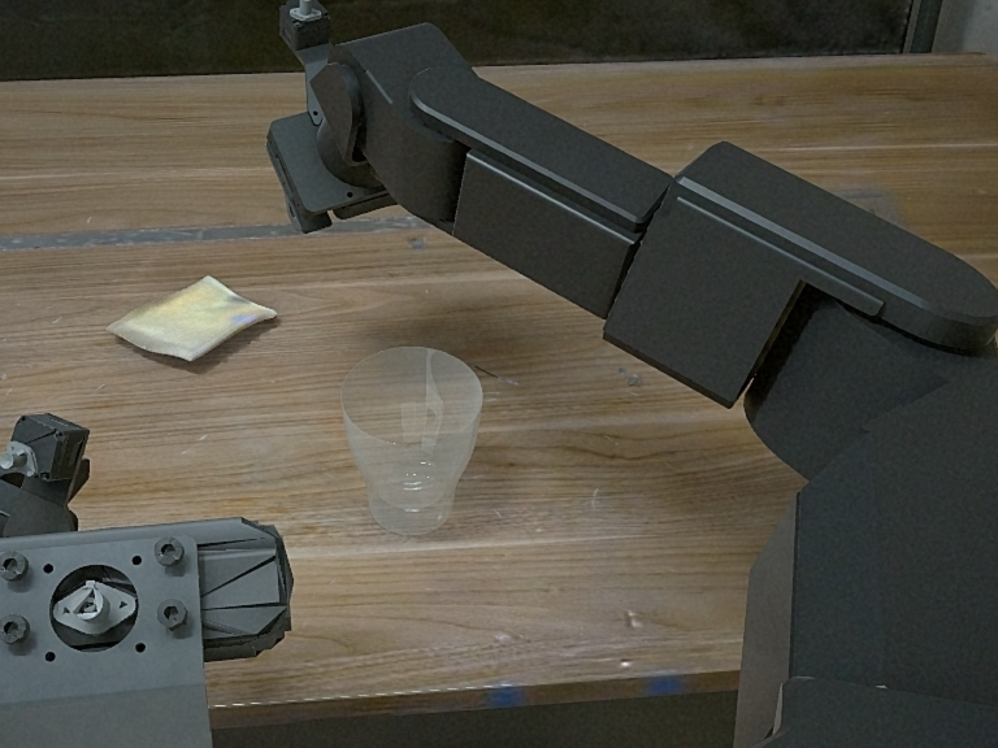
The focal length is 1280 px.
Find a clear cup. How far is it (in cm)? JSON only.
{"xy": [396, 429], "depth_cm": 87.3}
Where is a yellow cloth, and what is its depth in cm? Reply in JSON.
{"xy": [176, 324], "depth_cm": 98.2}
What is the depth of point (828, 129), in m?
1.245
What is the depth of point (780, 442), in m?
0.636
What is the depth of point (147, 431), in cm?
92.5
